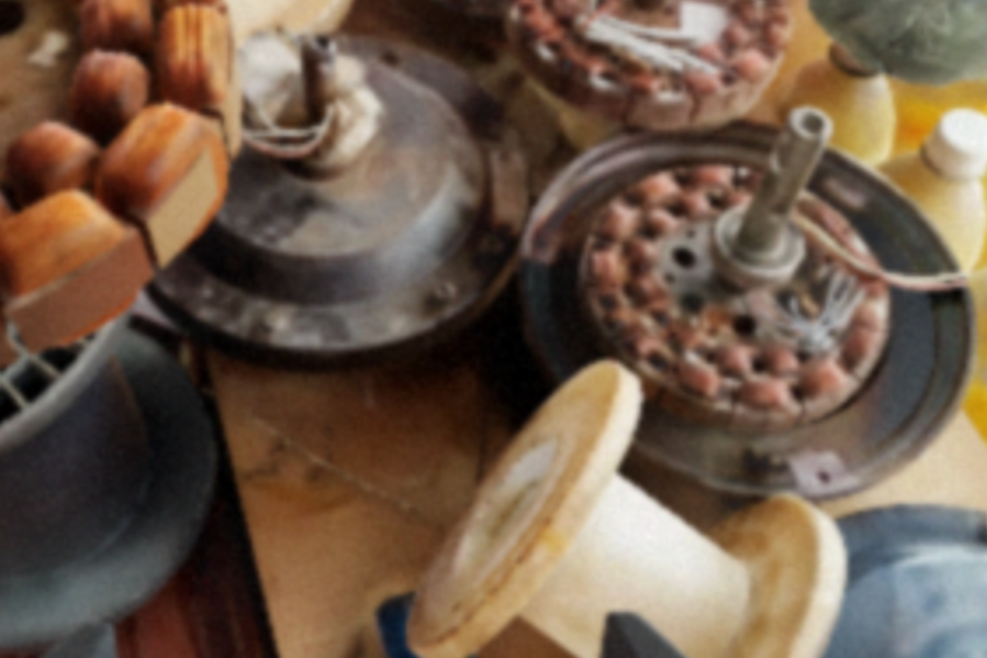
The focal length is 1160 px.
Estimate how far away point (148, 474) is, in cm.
49.5
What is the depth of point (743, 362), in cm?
44.3
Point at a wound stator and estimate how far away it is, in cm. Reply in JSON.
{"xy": [687, 246], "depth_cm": 47.7}
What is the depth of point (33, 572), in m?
0.469
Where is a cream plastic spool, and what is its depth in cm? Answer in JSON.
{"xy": [558, 481], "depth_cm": 36.5}
